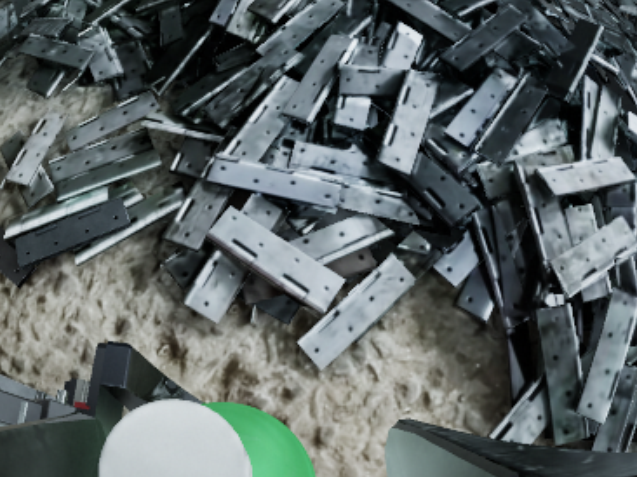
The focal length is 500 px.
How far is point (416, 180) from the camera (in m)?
0.473
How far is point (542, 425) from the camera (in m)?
0.364
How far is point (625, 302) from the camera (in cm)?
37.6
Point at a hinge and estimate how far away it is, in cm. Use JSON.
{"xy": [284, 265], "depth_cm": 42.6}
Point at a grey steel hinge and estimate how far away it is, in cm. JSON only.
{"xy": [70, 232], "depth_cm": 46.6}
